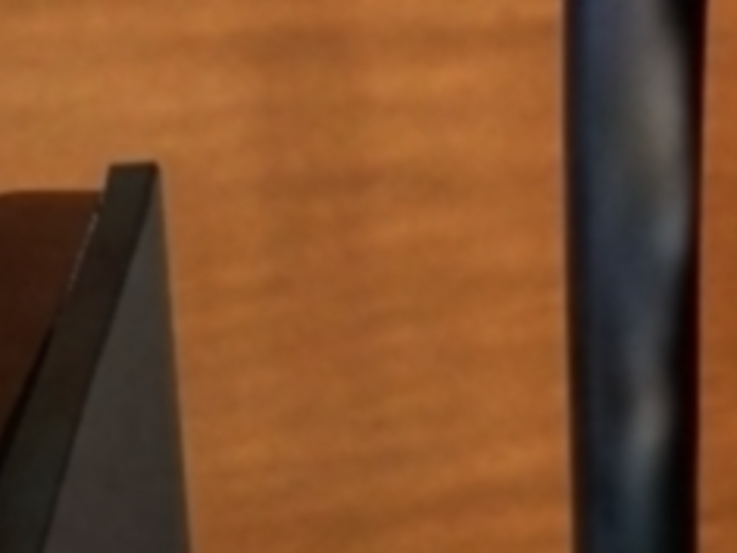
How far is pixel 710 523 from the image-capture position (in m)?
0.15

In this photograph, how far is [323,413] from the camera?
0.478ft

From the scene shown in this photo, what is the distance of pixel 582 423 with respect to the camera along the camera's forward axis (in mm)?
98

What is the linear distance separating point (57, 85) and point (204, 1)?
0.039 feet

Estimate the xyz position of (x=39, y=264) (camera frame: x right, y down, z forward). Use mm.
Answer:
(-13, -1, 72)

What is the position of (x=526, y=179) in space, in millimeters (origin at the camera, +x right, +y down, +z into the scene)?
(12, -7, 139)

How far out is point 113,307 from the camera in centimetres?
6.9

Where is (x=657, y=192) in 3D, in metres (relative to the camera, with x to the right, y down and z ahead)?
(0.014, -0.004, 0.090)

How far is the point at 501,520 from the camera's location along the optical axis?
0.15m

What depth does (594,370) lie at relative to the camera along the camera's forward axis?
0.10m

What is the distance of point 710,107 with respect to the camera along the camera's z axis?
0.14m

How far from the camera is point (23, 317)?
0.07 metres

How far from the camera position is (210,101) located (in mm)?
133

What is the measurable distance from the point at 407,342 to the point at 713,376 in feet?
0.09

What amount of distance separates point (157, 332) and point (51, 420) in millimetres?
17
